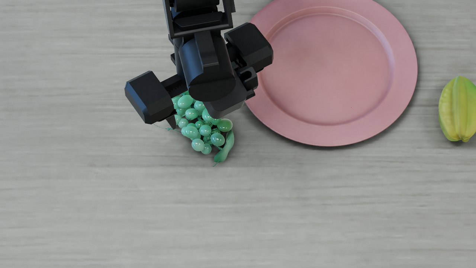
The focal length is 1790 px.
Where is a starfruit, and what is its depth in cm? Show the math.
Pixel: (455, 104)
Edges: (457, 76), (457, 141)
Size in pixels = 141 - 76 = 65 px
Real size ≈ 9.0 cm
Distance = focal length × real size / size in pixels = 1790 × 9.0 / 65 = 247.8 cm
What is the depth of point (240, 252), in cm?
231.3
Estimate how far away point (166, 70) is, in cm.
244.1
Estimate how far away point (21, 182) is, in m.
2.357
